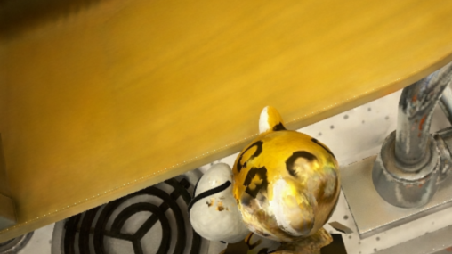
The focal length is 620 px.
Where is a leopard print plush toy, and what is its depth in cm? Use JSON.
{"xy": [293, 165], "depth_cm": 14.9}
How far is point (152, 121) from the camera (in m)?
0.224
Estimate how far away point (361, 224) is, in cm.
43.0
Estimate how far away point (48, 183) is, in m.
0.223
